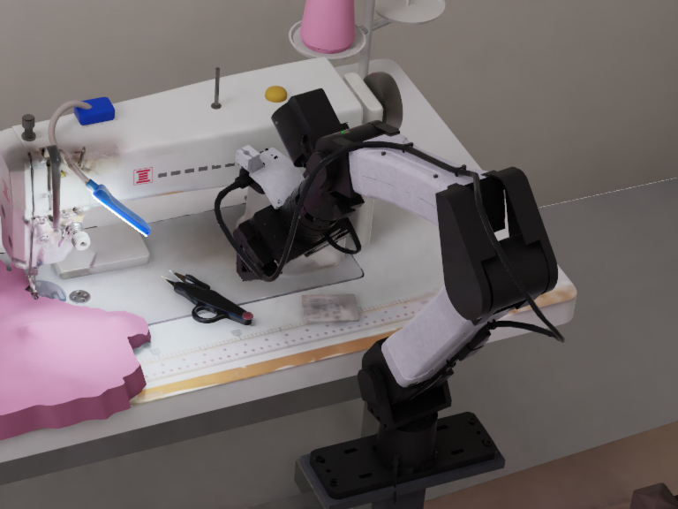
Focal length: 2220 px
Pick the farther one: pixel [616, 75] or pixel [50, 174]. The more distant is pixel [616, 75].
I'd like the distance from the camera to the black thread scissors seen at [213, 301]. Estimated at 8.5 ft.
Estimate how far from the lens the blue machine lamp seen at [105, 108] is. 8.2 ft or so.
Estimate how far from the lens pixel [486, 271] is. About 6.9 ft.
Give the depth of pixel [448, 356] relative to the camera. Close to 7.4 ft.
